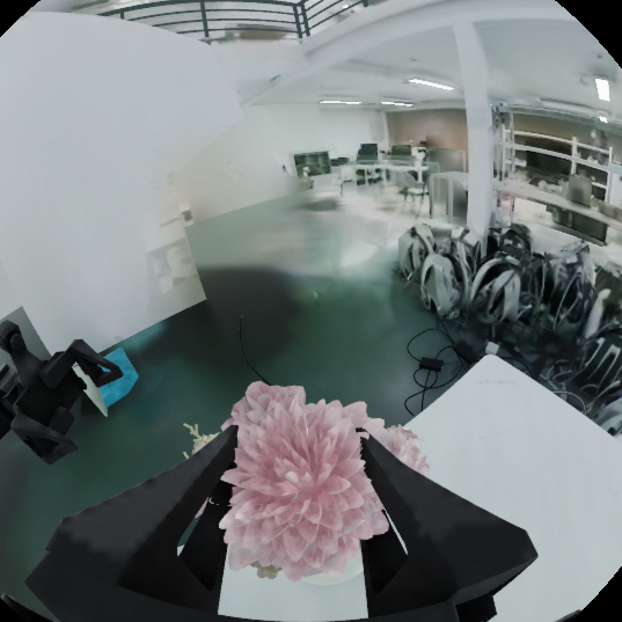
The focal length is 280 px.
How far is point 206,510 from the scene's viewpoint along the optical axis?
7.4cm

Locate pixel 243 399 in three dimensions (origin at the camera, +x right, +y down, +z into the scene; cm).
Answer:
(-3.0, 4.0, 12.1)

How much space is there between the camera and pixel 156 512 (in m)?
0.040

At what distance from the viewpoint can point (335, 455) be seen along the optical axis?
0.265 feet

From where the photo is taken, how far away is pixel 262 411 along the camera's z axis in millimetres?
107

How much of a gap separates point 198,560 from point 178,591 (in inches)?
1.20

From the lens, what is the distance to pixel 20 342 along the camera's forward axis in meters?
0.178

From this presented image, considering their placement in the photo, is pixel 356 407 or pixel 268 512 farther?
pixel 356 407

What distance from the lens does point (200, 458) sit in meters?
0.067

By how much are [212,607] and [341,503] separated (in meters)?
0.056

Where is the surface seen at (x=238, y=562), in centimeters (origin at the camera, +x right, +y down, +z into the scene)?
(-2.3, 8.4, 6.5)

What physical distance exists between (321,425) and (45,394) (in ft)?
1.108

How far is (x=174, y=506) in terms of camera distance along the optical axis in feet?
0.141

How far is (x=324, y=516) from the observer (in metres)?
0.073

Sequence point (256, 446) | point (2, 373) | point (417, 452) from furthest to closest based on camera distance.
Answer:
point (2, 373) → point (417, 452) → point (256, 446)

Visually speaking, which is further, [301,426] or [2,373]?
[2,373]

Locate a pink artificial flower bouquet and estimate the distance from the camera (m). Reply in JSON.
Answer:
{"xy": [293, 491], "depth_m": 0.077}

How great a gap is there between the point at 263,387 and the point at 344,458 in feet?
0.172
